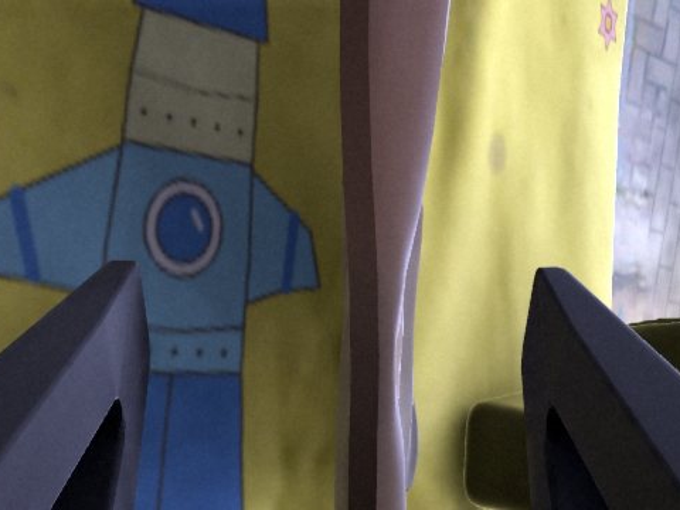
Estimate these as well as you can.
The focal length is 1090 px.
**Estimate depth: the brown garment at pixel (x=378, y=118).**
11.5 centimetres

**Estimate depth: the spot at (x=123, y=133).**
31.9 centimetres

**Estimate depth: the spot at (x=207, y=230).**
34.4 centimetres

